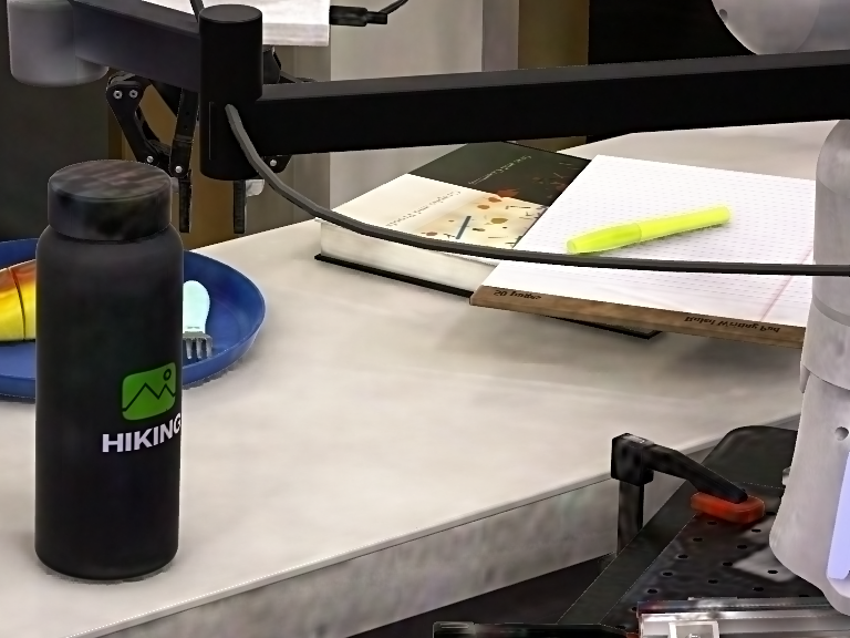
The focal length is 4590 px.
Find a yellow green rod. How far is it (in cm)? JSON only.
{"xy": [604, 242], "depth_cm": 296.8}
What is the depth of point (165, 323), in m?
2.527
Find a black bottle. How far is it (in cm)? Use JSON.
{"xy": [103, 328], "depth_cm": 251.2}
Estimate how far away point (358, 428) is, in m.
2.789
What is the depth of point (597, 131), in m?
1.821
